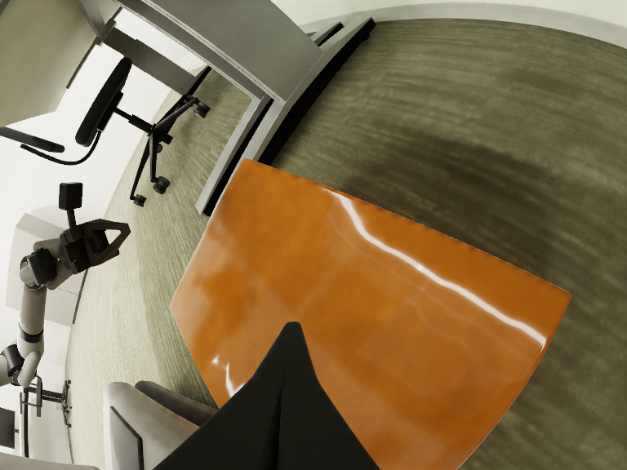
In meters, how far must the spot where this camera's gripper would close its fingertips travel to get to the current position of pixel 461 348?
0.109

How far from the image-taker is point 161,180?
3.537ft

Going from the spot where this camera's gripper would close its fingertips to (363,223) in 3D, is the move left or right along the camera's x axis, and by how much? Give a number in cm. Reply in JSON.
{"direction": "right", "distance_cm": 4.6}

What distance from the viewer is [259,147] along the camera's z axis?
0.563m

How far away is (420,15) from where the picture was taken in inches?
18.82

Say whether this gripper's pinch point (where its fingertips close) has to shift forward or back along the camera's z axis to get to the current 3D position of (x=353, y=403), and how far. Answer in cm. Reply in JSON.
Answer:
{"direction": "forward", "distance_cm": 7.2}

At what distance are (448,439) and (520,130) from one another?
0.367 m

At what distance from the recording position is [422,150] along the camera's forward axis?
38.2 centimetres

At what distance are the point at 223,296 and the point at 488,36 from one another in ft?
2.007

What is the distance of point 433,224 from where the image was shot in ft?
1.103

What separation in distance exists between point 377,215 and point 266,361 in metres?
0.168

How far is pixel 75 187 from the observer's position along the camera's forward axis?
1.067 ft

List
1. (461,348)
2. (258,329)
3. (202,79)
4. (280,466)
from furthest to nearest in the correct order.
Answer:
(202,79), (258,329), (461,348), (280,466)

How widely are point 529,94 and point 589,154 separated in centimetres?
13.0

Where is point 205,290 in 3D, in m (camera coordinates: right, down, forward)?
(-0.135, 0.069, 0.329)

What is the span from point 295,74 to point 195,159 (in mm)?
636

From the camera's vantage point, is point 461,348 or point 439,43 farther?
point 439,43

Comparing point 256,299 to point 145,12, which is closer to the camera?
point 256,299

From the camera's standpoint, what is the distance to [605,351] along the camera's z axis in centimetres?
15.4

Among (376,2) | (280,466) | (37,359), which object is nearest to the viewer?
(280,466)

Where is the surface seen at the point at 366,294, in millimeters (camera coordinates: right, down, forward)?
(38, 42, 195)

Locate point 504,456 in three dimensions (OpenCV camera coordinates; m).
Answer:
(0.201, 0.233, 0.179)

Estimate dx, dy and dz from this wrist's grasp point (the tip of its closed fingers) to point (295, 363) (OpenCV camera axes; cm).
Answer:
(0.3, -0.3, -3.0)

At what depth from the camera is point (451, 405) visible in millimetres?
129

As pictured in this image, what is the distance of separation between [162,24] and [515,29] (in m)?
0.701

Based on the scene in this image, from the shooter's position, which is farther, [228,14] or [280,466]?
[228,14]

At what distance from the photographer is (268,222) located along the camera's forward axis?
0.296 metres
